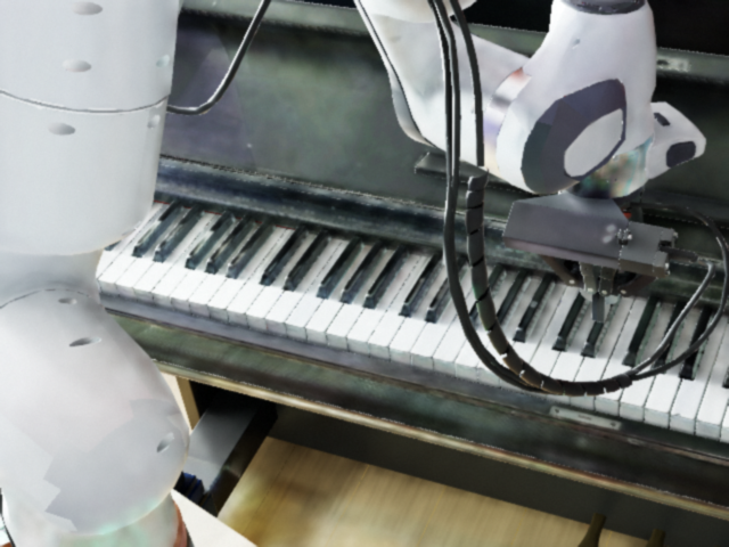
**If you measured from the camera, would the spot at [433, 532] or the spot at [271, 52] be closer?**
the spot at [271, 52]

**Okay, the spot at [140, 266] versus the spot at [420, 492]: which one's closer to the camera?**
the spot at [140, 266]

**Which one is more distant from the lens: the spot at [253, 479] or the spot at [654, 495]?**
the spot at [253, 479]

**Please report the distance between the lens and the spot at [357, 74]. Roughly is fine. Don't use digits.**
one hundred thirty-seven centimetres

**what's the real distance the spot at [271, 52] to the spot at [140, 266]
Roughly is fine. Don't use digits.**
twenty-eight centimetres

**What's the as-the-crow-flies distance from the spot at [654, 495] to the spot at [357, 74]? Roughly is fine. Don't use digits.**
fifty-four centimetres

